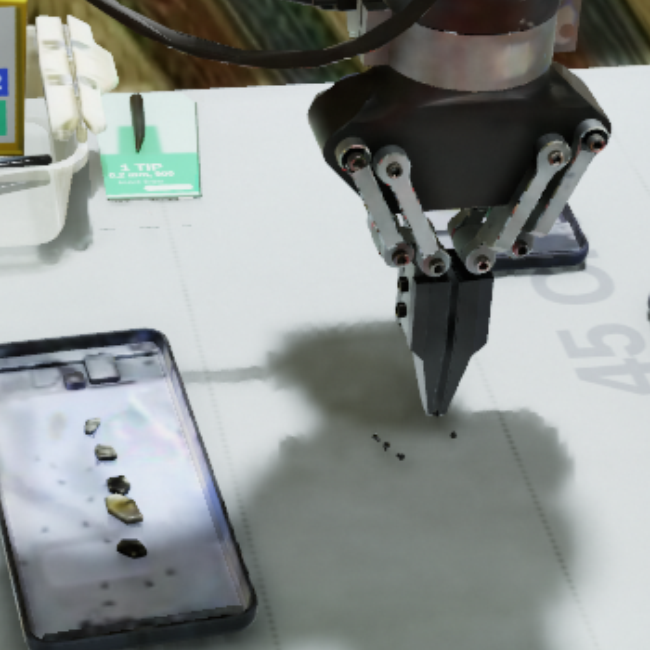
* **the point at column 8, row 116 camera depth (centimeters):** 93.2
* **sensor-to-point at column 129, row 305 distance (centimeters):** 85.6
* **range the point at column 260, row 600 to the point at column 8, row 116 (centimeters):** 28.8
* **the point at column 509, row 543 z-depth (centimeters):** 75.2
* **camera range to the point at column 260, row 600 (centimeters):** 72.4
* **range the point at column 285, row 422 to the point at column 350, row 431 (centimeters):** 2.3
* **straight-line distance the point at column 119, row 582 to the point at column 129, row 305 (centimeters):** 15.8
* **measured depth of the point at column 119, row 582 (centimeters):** 72.5
